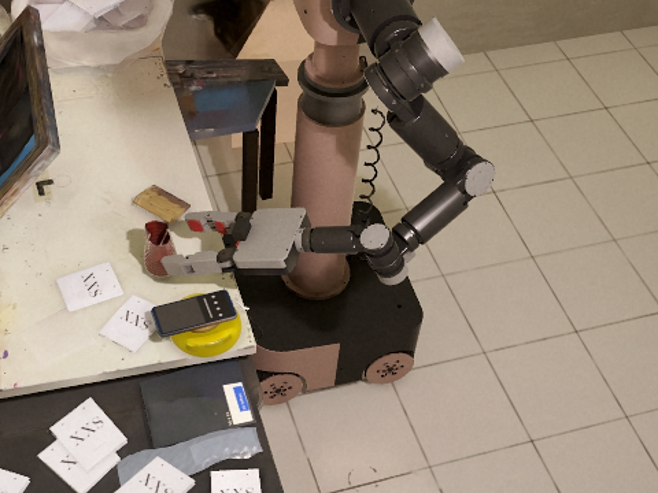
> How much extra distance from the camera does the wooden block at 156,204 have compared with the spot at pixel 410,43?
~44 cm.
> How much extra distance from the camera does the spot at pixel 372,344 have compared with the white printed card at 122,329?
~69 cm.
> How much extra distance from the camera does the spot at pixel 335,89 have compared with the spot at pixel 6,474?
~39 cm.
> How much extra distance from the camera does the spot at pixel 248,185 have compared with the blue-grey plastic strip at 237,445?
~101 cm.
